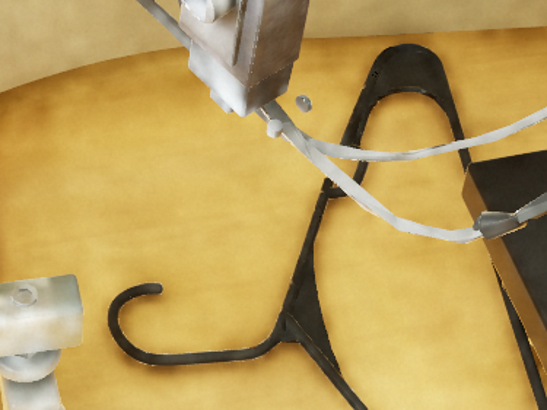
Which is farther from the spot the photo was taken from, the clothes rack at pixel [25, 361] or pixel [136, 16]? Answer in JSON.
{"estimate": "pixel [136, 16]"}
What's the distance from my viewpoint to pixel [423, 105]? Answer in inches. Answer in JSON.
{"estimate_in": 49.6}
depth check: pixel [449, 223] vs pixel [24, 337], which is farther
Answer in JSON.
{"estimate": "pixel [449, 223]"}
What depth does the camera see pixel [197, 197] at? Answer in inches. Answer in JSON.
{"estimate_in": 46.9}
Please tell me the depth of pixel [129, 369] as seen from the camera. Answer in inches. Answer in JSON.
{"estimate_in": 43.5}
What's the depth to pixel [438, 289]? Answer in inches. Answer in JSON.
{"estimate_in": 45.8}
